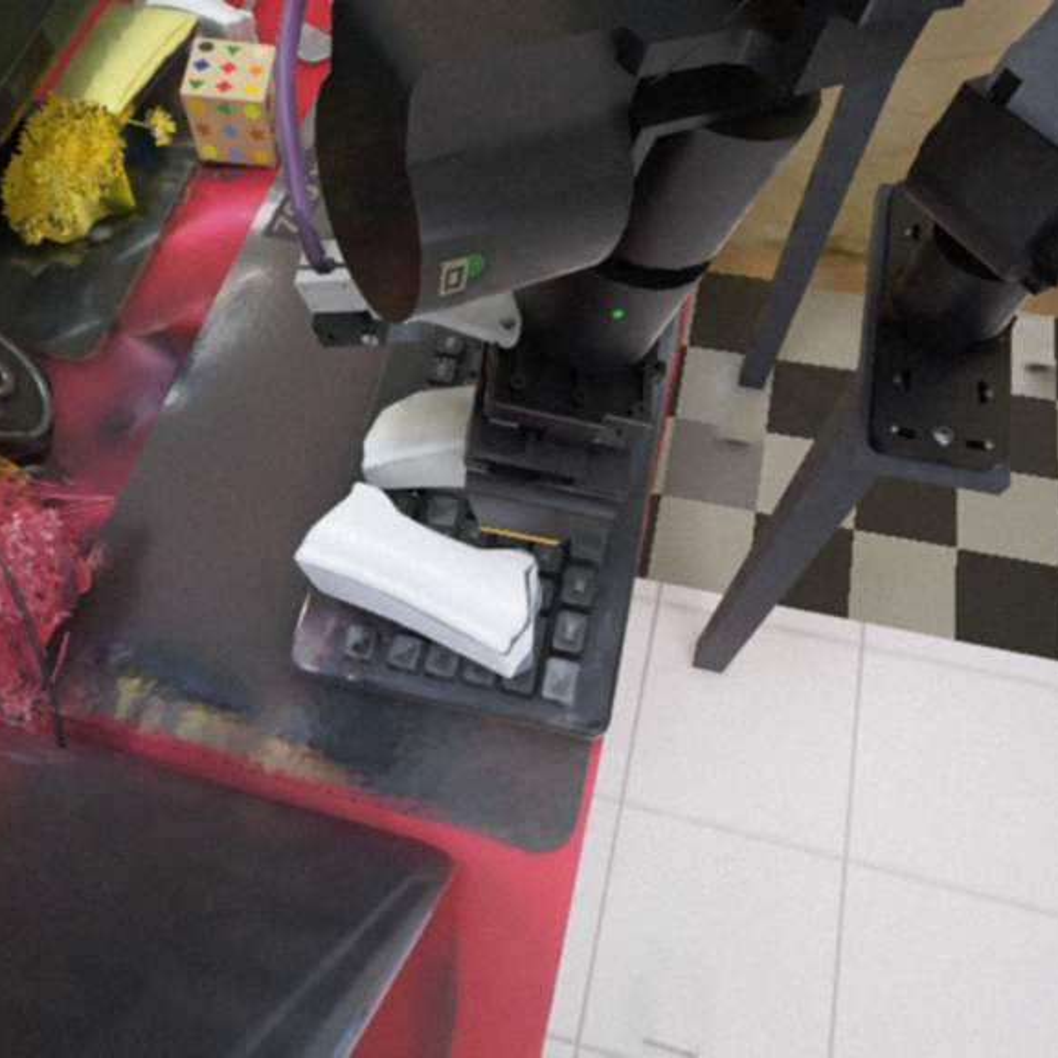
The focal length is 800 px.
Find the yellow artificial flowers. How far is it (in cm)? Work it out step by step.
Position in the image: (54, 201)
Edges: (3, 171), (123, 160)
Size in pixels = sqrt((123 - 3)^2 + (171 - 160)^2) = 121 px
Real size: about 8.1 cm
Depth = focal length * real size / size in pixels = 800 * 8.1 / 121 = 53.6 cm
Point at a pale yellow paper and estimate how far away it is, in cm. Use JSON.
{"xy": [142, 48], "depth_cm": 54.0}
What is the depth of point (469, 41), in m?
0.153
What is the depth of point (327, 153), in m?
0.197
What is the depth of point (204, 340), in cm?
51.7
